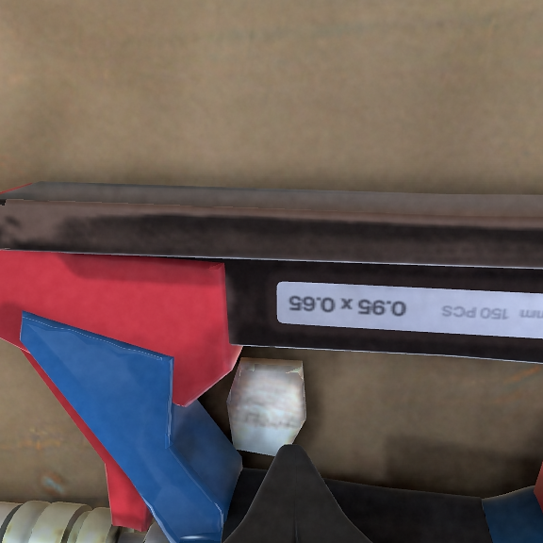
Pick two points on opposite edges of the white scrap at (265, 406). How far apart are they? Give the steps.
True size: about 1.9 cm
Edges: (227, 404), (306, 409)
Size in pixels = sqrt((306 - 227)^2 + (409 - 404)^2) = 79 px
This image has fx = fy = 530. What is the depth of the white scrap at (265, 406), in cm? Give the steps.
Depth = focal length * true size / size in pixels = 530 * 1.9 / 79 = 12.7 cm
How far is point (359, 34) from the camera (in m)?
0.101
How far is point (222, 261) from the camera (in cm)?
9.8
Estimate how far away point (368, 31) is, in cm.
10.1
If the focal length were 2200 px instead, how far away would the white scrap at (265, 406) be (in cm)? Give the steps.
Depth = focal length * true size / size in pixels = 2200 * 1.9 / 79 = 52.9 cm
